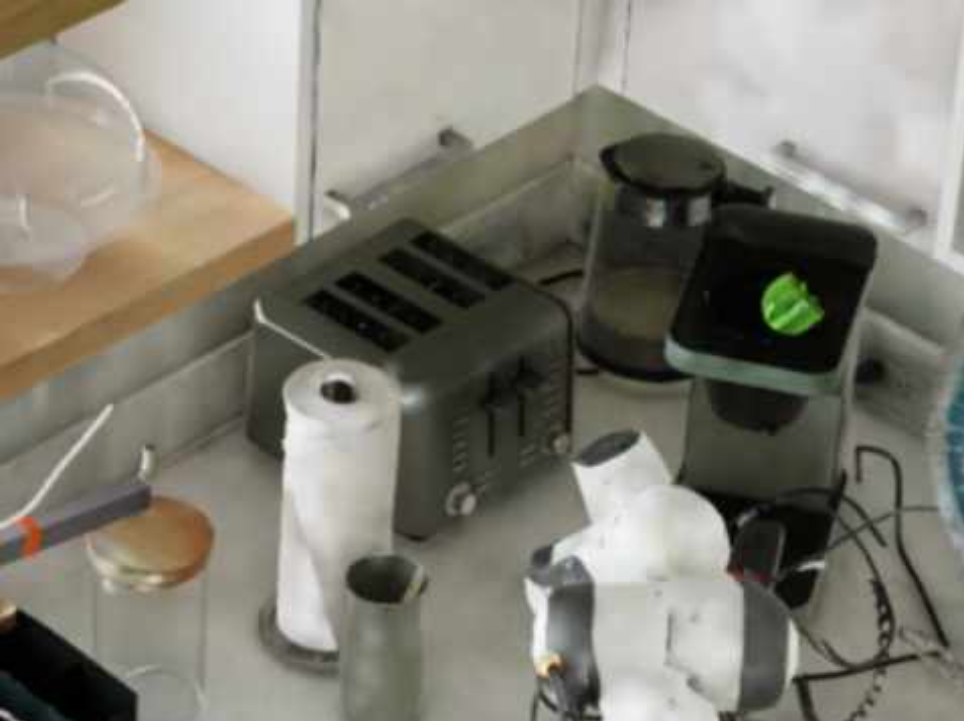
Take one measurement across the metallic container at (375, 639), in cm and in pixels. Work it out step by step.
Physical size: about 7.8 cm
Opposite edges: (343, 638), (424, 642)
Size in pixels = sqrt((424 - 343)^2 + (642 - 638)^2) = 81 px
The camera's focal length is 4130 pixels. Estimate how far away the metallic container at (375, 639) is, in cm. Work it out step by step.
Distance = focal length * physical size / size in pixels = 4130 * 7.8 / 81 = 397.7 cm
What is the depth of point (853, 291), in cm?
413.3
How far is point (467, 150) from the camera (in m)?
3.938
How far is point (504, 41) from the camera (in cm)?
396.8
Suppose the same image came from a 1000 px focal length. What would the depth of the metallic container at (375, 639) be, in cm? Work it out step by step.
Distance = focal length * physical size / size in pixels = 1000 * 7.8 / 81 = 96.3 cm
